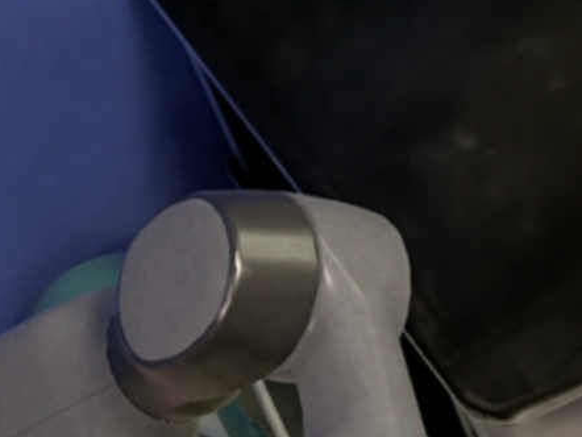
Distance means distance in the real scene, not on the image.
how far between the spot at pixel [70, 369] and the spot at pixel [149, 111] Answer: Approx. 41 centimeters.
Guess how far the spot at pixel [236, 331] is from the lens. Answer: Approx. 207 centimeters.
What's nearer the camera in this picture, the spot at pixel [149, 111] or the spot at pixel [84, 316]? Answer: The spot at pixel [84, 316].
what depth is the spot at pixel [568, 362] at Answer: Approx. 228 centimeters.
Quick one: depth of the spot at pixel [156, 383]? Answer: Approx. 215 centimeters.
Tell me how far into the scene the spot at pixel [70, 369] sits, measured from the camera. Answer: Approx. 221 centimeters.
